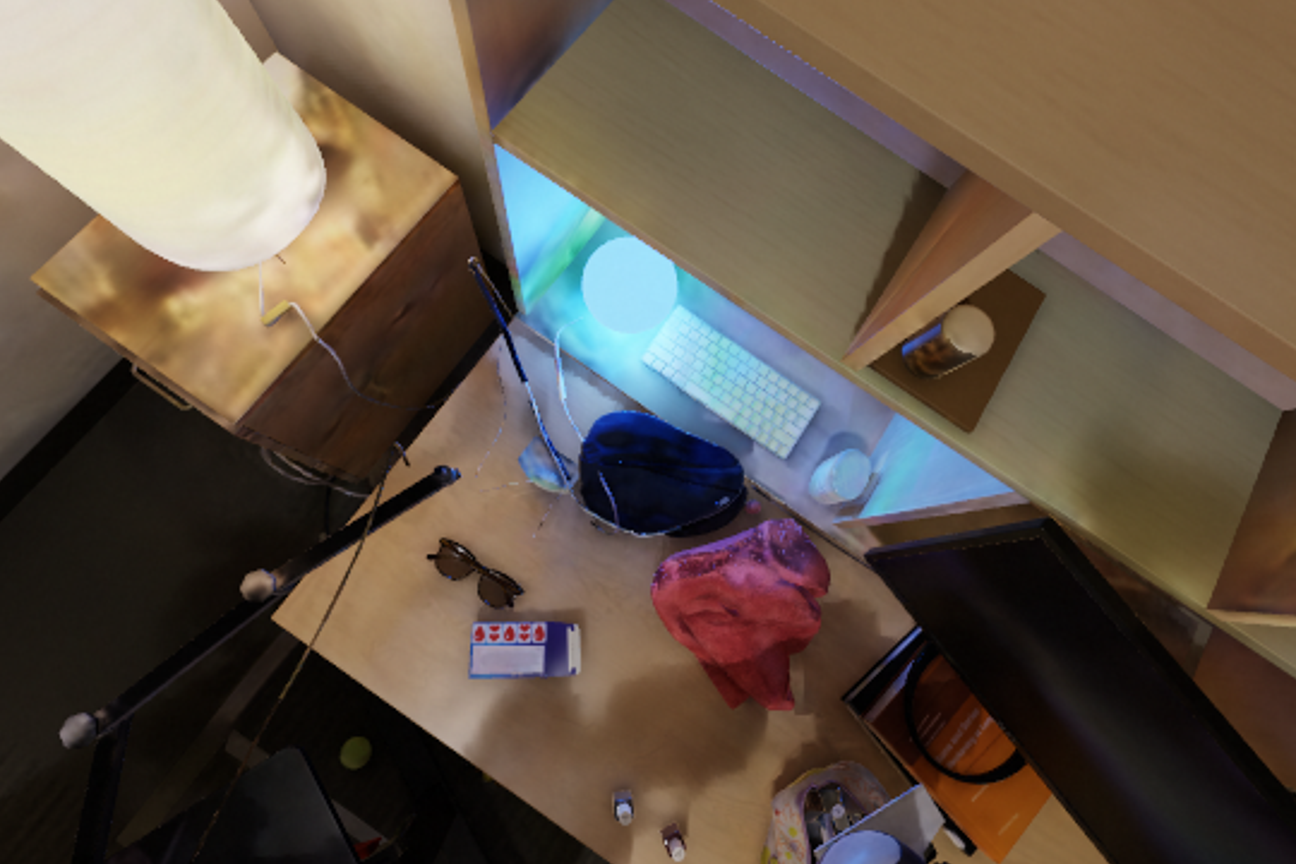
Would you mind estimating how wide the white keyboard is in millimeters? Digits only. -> 114
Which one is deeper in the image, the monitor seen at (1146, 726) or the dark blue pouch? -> dark blue pouch
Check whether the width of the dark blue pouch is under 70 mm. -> No.
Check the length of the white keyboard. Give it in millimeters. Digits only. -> 281
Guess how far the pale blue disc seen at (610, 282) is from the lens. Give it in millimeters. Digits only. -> 950
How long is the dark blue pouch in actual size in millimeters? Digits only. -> 263
